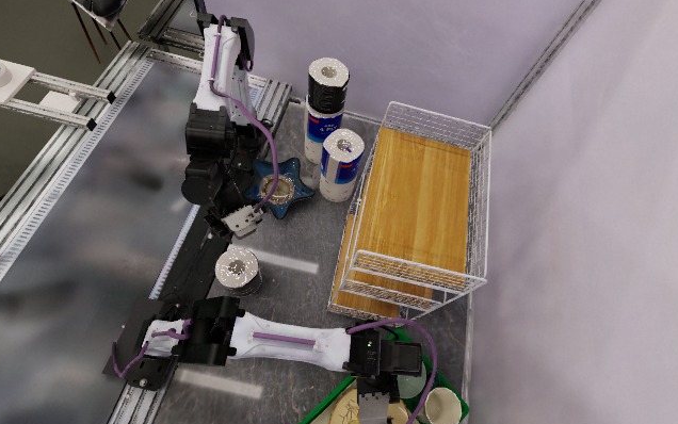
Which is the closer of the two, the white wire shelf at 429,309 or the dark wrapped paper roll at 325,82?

That's the white wire shelf.

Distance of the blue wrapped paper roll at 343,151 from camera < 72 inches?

Yes.

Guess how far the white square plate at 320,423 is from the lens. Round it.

I'd estimate 31 inches.

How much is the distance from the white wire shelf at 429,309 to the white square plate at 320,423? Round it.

My estimate is 15 inches.

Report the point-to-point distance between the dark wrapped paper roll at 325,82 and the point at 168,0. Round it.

I get 39 inches.

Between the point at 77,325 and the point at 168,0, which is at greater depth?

It would be the point at 168,0.

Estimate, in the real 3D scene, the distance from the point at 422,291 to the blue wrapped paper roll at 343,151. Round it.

Approximately 16 inches.

